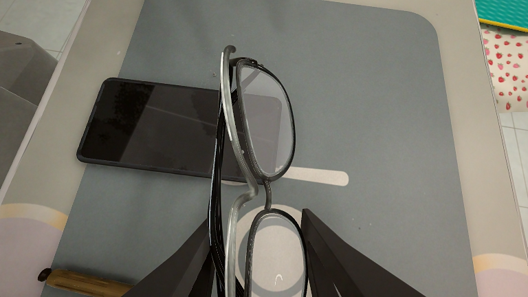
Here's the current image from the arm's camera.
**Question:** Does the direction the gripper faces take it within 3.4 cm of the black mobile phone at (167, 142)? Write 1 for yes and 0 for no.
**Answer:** 0

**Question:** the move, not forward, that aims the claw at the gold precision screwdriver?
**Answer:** Left by 12.5 cm and down by 5.6 cm.

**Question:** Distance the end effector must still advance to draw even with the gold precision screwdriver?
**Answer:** Roughly 1.0 cm.

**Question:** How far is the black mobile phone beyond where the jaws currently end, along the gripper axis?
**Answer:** Roughly 7.8 cm.

